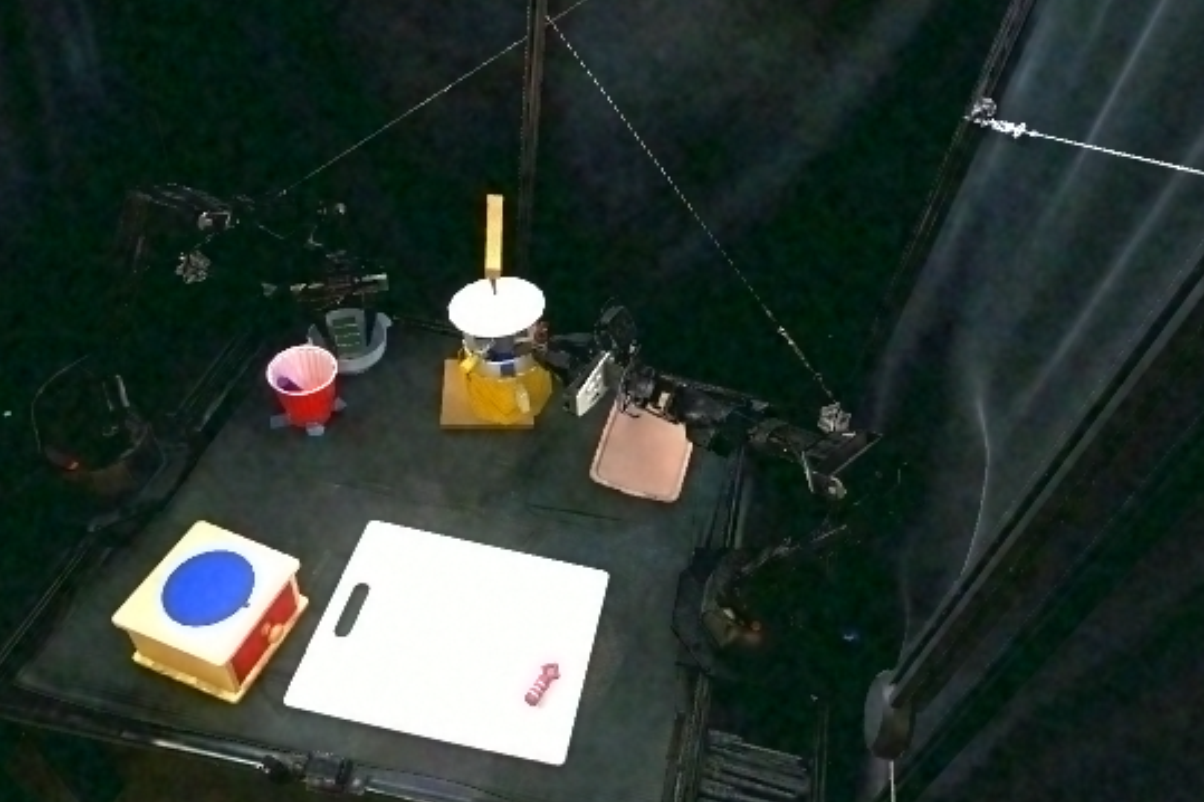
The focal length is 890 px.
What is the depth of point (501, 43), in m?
1.249
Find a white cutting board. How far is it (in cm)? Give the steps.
Position in the image: (425, 675)
Opposite edges: (324, 612), (587, 670)
Span in pixels = √((587 − 324)² + (670 − 612)²) = 269 px
Physical span ≈ 36.4 cm
Distance from the camera = focal length × physical span ÷ span in pixels = 890 × 36.4 ÷ 269 = 120.4 cm
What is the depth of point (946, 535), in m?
1.171
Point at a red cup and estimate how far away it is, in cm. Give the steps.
Position in the image: (302, 369)
Opposite edges: (302, 346), (309, 435)
Span in pixels = √((309 − 302)² + (435 − 346)²) = 89 px
Physical span ≈ 14.2 cm
Distance from the camera = focal length × physical span ÷ span in pixels = 890 × 14.2 ÷ 89 = 142.0 cm
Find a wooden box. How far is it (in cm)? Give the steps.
Position in the image: (255, 637)
Opposite edges: (155, 567), (274, 652)
Span in pixels = √((274 − 155)² + (652 − 567)²) = 146 px
Physical span ≈ 18.3 cm
Distance from the camera = focal length × physical span ÷ span in pixels = 890 × 18.3 ÷ 146 = 111.6 cm
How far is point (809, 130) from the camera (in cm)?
126.6
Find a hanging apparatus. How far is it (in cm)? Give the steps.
Position in the image: (508, 311)
Opposite edges: (449, 310), (538, 317)
Span in pixels = √((538 − 449)² + (317 − 310)²) = 89 px
Physical span ≈ 12.6 cm
Distance from the camera = focal length × physical span ÷ span in pixels = 890 × 12.6 ÷ 89 = 126.0 cm
